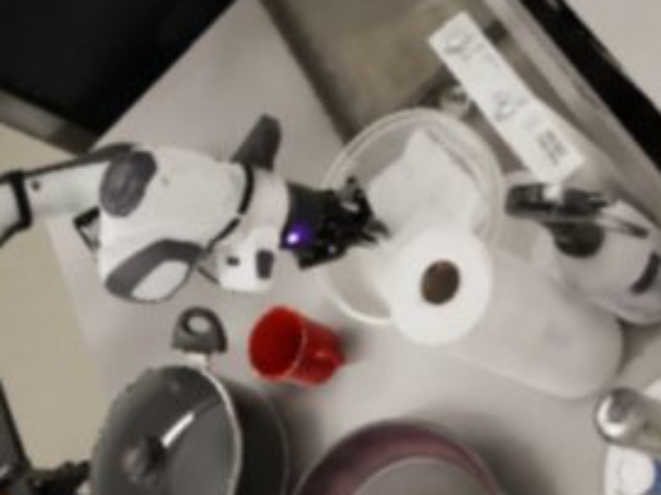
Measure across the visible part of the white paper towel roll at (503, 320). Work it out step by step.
True size ≈ 10.6 cm
Edges: (480, 367), (531, 266)
Apparent size = √((531 - 480)² + (367 - 266)²) = 113 px
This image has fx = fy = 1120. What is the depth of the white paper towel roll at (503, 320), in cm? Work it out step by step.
Distance from the camera = focal length · true size / apparent size = 1120 · 10.6 / 113 = 105.1 cm
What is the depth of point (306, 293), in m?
1.452
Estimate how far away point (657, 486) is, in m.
1.036
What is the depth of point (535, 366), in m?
1.074
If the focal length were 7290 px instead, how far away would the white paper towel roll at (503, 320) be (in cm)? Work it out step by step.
Distance from the camera = focal length · true size / apparent size = 7290 · 10.6 / 113 = 683.8 cm
